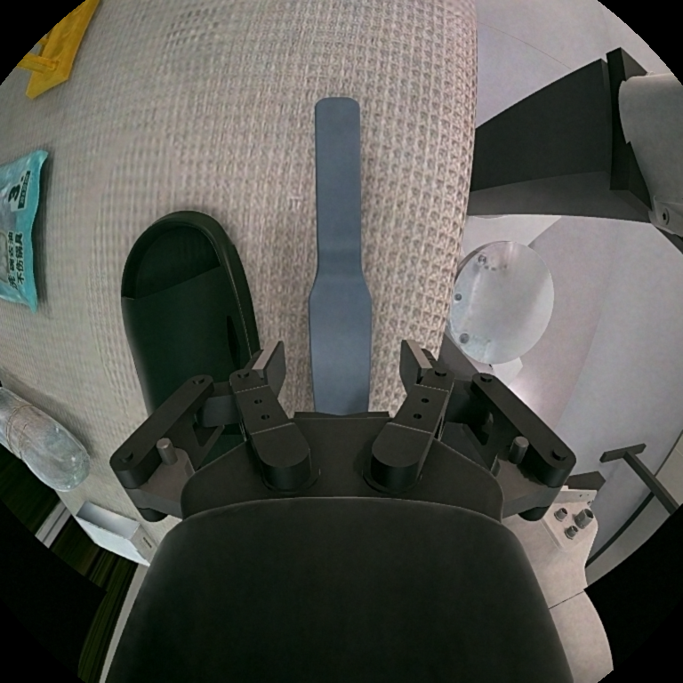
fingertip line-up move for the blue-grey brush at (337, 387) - left 0.00 meters / down 0.03 meters
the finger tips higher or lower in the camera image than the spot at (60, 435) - higher
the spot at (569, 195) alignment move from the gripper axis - right 0.29 meters / up 0.14 meters
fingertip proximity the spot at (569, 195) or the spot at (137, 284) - the spot at (137, 284)
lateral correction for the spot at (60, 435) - left
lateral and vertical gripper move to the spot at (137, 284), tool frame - left 0.16 meters / up 0.04 meters
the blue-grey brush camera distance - 0.19 meters
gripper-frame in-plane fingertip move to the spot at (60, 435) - left 0.33 meters / down 0.11 meters
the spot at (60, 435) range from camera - 0.22 meters
